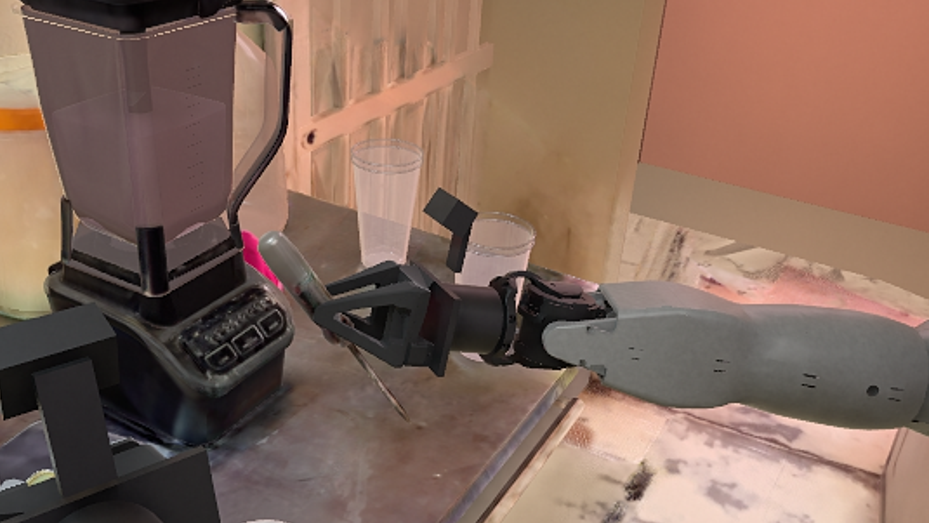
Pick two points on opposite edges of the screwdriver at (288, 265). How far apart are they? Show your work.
Physical size ≈ 6.9 cm
Edges: (265, 234), (318, 305)
Size in pixels = √((318 - 265)² + (305 - 234)²) = 89 px
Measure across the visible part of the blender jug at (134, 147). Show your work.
Physical size ≈ 20.8 cm
Edges: (52, 149), (279, 146)
Size in pixels = √((279 - 52)² + (149 - 146)²) = 227 px
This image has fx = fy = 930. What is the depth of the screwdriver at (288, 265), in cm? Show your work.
Distance = focal length · physical size / size in pixels = 930 · 6.9 / 89 = 72.1 cm
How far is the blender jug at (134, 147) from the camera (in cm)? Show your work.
Distance = focal length · physical size / size in pixels = 930 · 20.8 / 227 = 85.2 cm
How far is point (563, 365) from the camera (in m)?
0.797
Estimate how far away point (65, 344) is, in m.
0.334
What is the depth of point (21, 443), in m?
0.901
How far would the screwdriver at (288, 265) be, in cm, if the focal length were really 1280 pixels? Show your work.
Distance = focal length · physical size / size in pixels = 1280 · 6.9 / 89 = 99.2 cm
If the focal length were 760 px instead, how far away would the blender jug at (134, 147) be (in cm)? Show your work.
Distance = focal length · physical size / size in pixels = 760 · 20.8 / 227 = 69.6 cm
